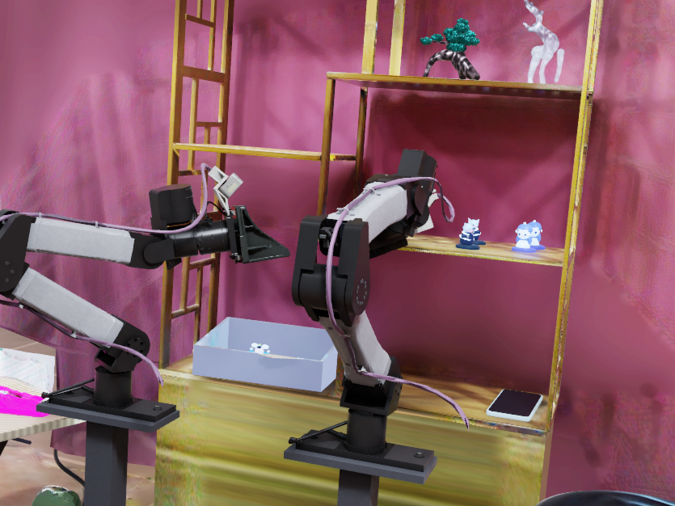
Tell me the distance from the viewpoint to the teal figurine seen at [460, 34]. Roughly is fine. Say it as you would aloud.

one hundred sixty-six centimetres

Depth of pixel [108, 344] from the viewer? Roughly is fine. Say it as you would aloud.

one hundred fifty-one centimetres

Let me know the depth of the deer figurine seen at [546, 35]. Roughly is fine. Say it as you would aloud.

one hundred sixty-three centimetres

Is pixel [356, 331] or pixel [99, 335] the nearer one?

pixel [356, 331]

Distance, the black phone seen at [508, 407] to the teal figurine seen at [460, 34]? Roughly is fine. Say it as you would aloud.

seventy centimetres

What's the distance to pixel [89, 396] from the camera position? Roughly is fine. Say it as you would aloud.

one hundred sixty-one centimetres

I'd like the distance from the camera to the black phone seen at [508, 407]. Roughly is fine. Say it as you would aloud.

one hundred seventy-two centimetres

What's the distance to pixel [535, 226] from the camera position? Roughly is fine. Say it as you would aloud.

one hundred seventy-eight centimetres

